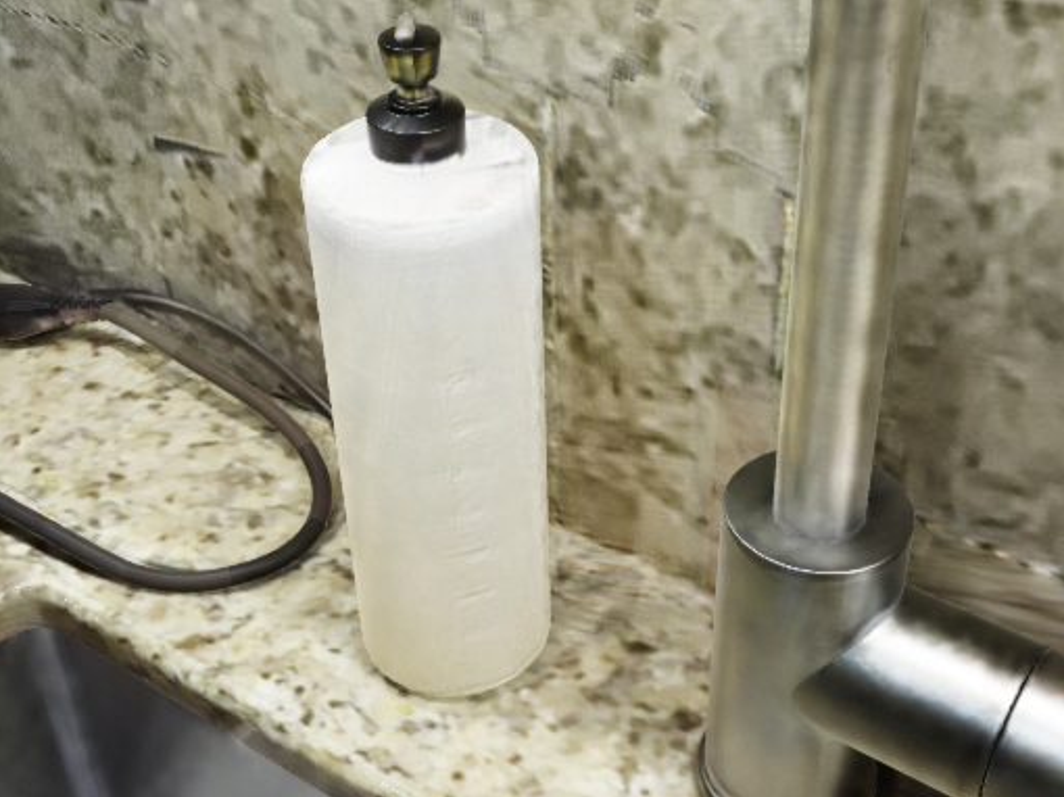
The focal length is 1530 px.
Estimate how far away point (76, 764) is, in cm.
57.6
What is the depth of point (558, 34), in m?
0.418
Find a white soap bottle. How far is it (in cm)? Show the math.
Position in the image: (434, 610)
Endpoints: (332, 411), (544, 398)
Apparent size = sqrt((544 - 332)^2 + (411 - 398)^2) = 212 px
Actual size: about 5.9 cm
Distance from the camera = focal length * actual size / apparent size = 1530 * 5.9 / 212 = 42.6 cm
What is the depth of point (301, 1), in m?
0.472
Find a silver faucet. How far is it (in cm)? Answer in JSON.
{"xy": [879, 80], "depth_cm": 30.0}
